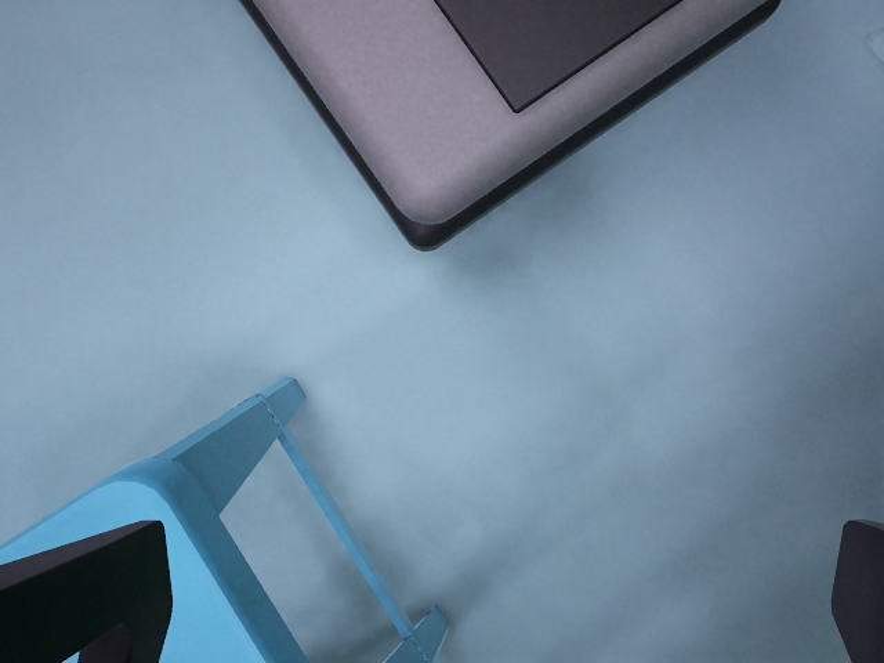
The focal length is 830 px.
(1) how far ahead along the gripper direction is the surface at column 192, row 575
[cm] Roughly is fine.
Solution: 35cm
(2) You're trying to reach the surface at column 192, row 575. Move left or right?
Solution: left
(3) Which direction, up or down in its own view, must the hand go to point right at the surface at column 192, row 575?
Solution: down
